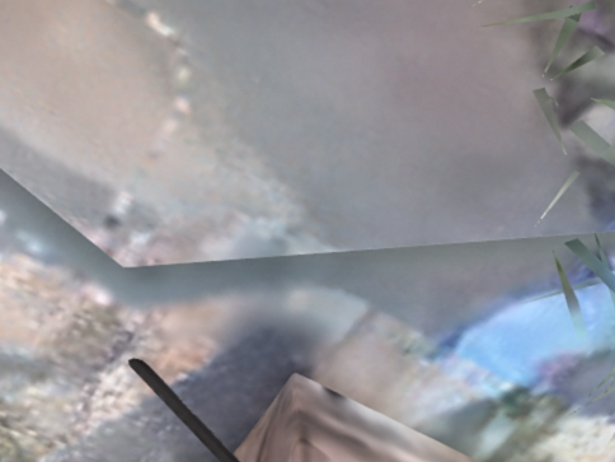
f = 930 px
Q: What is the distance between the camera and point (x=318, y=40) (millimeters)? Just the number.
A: 173
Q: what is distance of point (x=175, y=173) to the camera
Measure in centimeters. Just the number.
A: 19.0
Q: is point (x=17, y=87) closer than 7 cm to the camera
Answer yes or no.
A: no
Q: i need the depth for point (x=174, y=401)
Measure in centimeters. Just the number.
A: 21.8
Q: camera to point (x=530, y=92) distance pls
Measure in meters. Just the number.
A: 0.178
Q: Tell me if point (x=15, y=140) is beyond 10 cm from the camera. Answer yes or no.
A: yes
